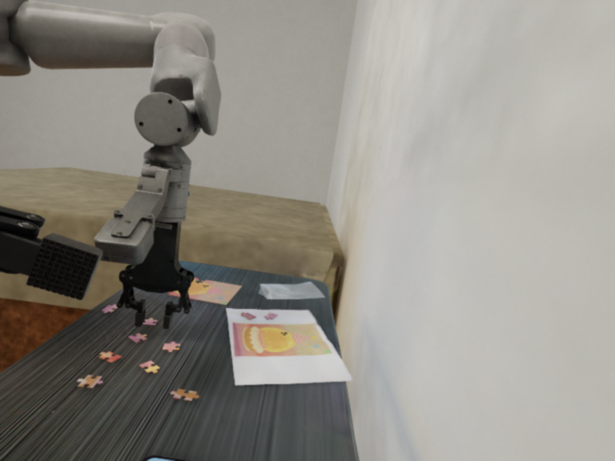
If I'm looking through this camera, how far away is the white reference picture sheet near (271,358) in cm? Number only.
49.7
Guess how far the partly assembled puzzle near (198,290) is from the lens. Report lengths in cm. Number only.
69.1
Where along the depth axis is the clear plastic bag near (297,292), counting from the camera in cm? Number only.
74.4
Checking: how far is the white reference picture sheet near (271,358) from the clear plastic bag near (297,292) in cm? Number only.
25.4
Range to point (147,184) in cm? Number only.
40.7
Depth of point (180,22) from the viewer in cm? Number only.
62.5
Find the distance between point (2,256) and the camera. Report lengths in cm. Number only.
12.2
